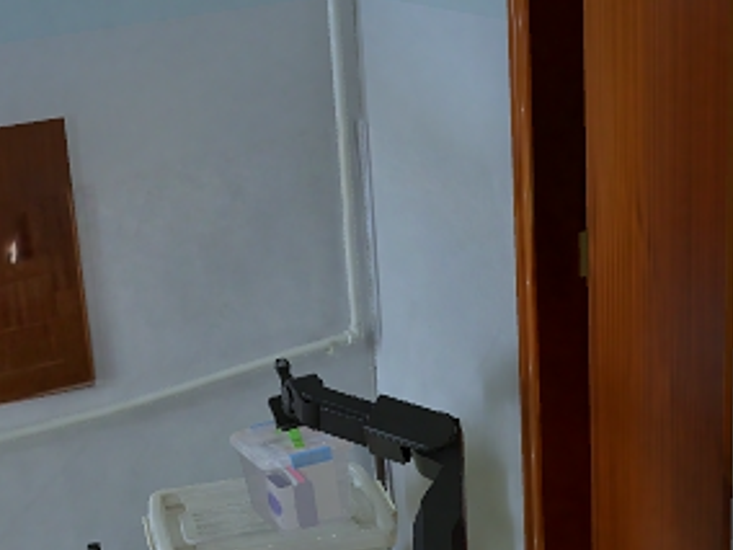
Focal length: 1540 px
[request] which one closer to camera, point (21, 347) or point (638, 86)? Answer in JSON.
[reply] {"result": "point (638, 86)"}
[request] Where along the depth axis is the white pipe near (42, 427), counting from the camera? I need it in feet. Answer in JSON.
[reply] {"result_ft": 11.2}
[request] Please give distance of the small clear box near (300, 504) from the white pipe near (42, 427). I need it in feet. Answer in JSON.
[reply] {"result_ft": 2.3}
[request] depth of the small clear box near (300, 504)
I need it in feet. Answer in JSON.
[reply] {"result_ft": 10.1}
